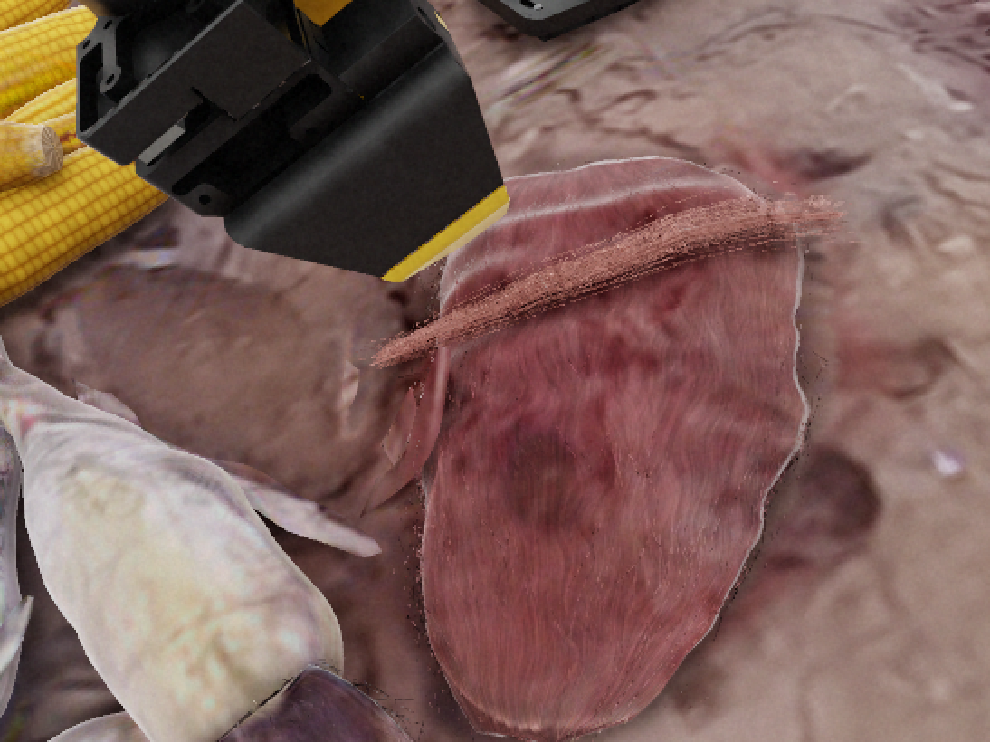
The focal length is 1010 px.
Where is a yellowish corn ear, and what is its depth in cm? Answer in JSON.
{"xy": [163, 543], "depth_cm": 30.5}
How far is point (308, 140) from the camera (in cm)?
20.3
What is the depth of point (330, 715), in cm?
24.3
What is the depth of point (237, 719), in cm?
25.3
